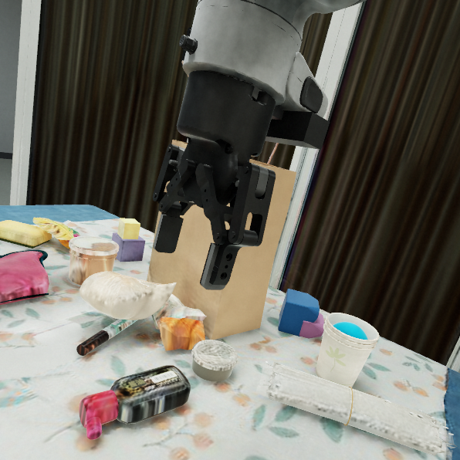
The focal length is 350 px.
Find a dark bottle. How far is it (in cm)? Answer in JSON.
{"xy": [153, 383], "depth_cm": 36.4}
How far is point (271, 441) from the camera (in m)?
0.37
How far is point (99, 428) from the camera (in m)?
0.31
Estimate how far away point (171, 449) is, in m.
0.33
